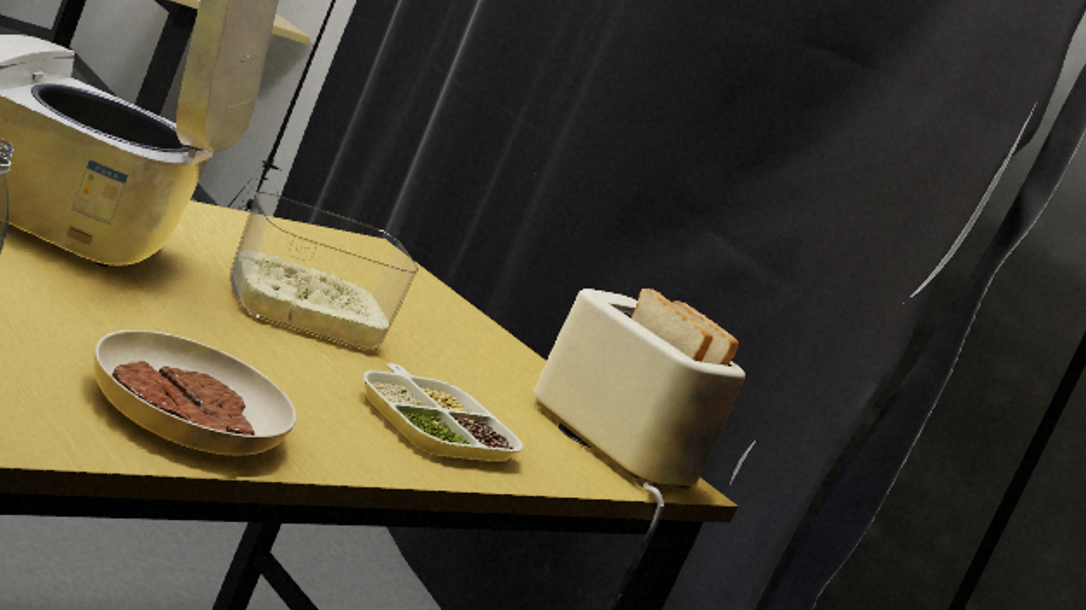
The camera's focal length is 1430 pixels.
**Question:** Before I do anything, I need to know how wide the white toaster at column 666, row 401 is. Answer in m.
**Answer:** 0.16 m

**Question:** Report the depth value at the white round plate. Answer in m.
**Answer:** 1.44 m

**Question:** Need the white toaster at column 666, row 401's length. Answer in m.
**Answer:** 0.23 m

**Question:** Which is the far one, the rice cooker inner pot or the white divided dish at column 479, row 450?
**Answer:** the rice cooker inner pot

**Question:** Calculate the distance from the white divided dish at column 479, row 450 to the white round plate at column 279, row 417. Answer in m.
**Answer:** 0.26 m

